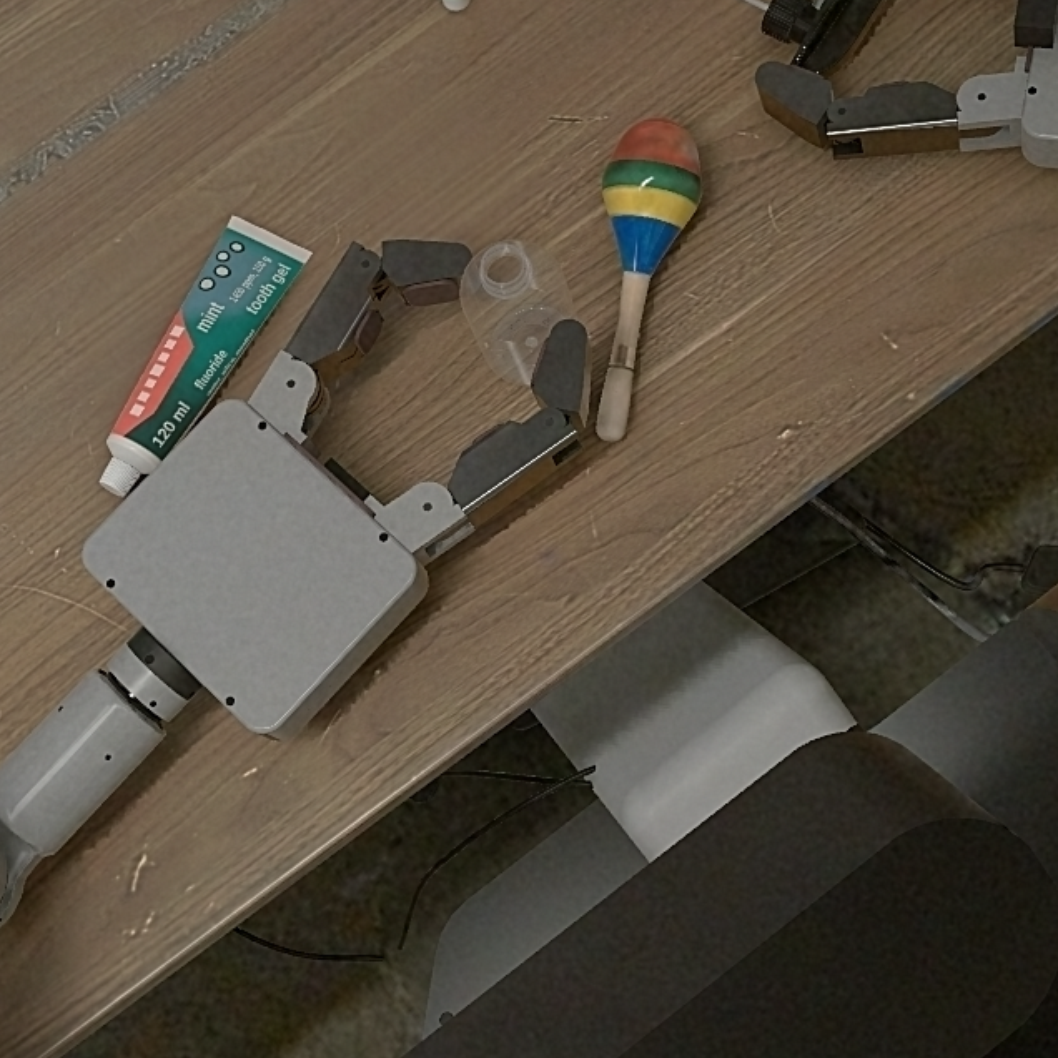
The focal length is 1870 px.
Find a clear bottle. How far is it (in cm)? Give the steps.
Position in the image: (506, 271)
Opposite edges: (472, 332), (568, 289)
Span in the image = sqrt((568 - 472)^2 + (332 - 289)^2) = 105 px
Real span ≈ 6.0 cm
Distance = focal length * real span / span in the image = 1870 * 6.0 / 105 = 106.9 cm
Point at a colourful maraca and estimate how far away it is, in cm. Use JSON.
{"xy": [656, 155], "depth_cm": 109.8}
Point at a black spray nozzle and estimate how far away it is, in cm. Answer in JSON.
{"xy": [847, 2], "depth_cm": 114.9}
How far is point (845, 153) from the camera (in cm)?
113.0
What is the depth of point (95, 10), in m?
1.235
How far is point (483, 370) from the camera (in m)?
1.131
